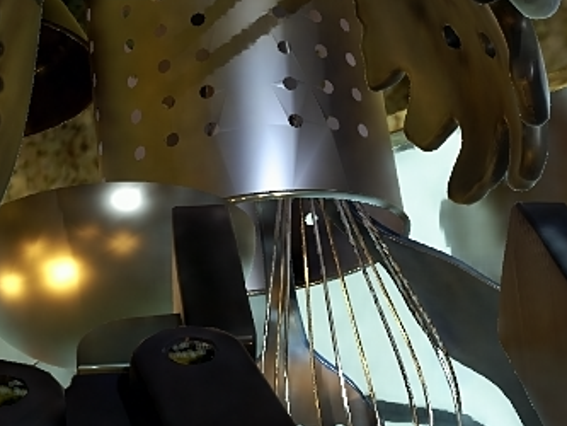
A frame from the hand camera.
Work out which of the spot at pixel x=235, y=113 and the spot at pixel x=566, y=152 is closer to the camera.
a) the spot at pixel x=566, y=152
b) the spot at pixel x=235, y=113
b)
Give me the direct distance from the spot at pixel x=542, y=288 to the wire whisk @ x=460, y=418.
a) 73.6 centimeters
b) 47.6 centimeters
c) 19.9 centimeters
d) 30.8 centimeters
d)
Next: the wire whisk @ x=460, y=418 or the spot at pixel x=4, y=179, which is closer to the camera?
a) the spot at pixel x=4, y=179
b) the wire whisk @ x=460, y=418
a)
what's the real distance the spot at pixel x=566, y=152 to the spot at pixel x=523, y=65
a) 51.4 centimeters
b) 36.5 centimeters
b)
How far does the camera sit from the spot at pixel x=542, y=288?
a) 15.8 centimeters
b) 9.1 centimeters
a)
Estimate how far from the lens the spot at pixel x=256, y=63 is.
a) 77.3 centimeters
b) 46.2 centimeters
b)
